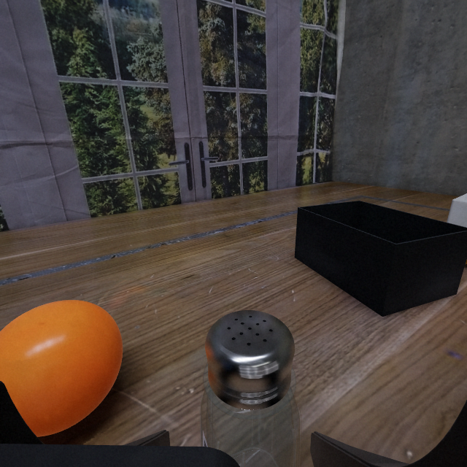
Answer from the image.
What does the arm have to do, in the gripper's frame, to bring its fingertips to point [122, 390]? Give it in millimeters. Measured from the fingertips in gripper coordinates, point [122, 390] lies 85 mm to the left, 29 mm down and 59 mm forward.
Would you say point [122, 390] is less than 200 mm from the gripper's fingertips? Yep.
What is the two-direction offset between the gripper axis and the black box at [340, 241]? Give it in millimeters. It's 115 mm to the right and 44 mm up.
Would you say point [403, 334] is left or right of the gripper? It's right for point [403, 334].
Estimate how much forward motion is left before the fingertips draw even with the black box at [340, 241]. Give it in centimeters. Close to 20.4 cm.
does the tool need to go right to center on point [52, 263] Nope.
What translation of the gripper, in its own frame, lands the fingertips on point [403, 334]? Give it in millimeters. In the end effector's own frame, reaching point [403, 334] takes a move of 149 mm to the right, 21 mm down and 121 mm forward.
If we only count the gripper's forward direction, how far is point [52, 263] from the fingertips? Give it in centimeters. Around 27.4 cm forward.
